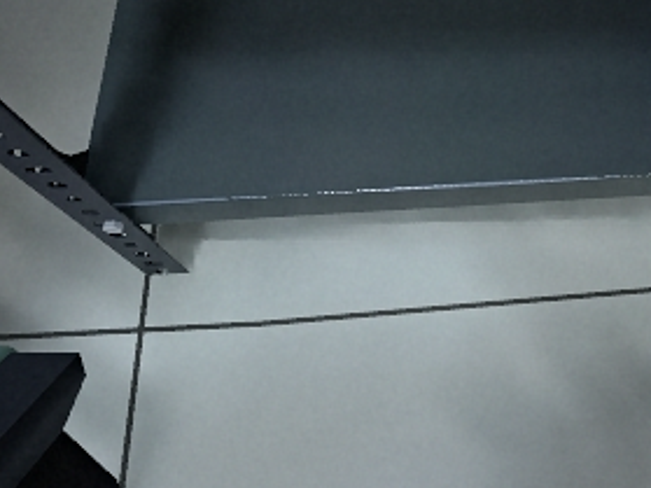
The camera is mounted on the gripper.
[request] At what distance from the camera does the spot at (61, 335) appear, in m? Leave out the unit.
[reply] 0.595
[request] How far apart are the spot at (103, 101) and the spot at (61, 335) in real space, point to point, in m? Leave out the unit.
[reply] 0.188
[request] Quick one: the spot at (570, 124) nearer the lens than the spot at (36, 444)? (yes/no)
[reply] No.
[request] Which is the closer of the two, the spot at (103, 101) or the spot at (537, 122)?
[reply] spot at (537, 122)
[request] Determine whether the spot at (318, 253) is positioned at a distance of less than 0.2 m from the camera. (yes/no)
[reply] No.
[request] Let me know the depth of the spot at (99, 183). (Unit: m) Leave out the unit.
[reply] 0.505
